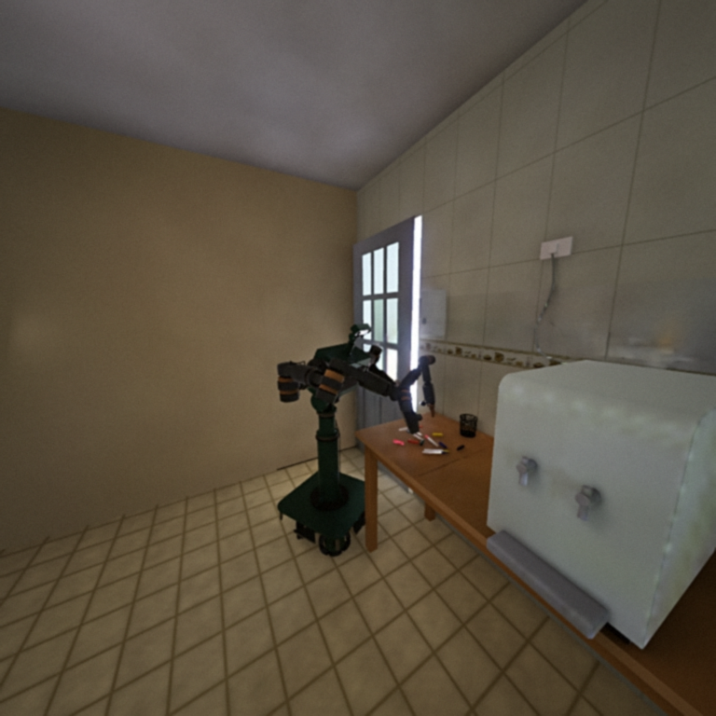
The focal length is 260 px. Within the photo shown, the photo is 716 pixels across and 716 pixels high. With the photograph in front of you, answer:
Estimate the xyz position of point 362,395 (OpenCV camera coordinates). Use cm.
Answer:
(4.1, 37.1, 258.2)

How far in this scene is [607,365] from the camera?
0.793 meters

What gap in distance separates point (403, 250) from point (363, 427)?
5.477 ft

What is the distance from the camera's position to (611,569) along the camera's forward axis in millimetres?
522

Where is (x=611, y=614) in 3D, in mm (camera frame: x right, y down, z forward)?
(509, 516, 529)

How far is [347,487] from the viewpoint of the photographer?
1789 millimetres

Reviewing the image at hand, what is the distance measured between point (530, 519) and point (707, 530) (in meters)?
0.369

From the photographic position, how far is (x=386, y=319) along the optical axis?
6.955 ft

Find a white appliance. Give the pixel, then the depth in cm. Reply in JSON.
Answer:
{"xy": [621, 550], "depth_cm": 50.5}

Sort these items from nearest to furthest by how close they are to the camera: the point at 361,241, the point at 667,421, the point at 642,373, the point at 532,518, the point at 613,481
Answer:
the point at 667,421, the point at 613,481, the point at 532,518, the point at 642,373, the point at 361,241

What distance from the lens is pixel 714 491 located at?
567mm

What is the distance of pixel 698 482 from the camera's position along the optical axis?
1.579 feet

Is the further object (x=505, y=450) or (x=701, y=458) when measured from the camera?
(x=505, y=450)

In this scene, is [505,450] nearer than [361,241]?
Yes

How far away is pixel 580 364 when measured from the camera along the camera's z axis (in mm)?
825

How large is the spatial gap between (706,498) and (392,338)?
1656 mm

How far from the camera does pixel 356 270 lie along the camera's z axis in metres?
2.445

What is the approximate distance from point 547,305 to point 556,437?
2.392ft
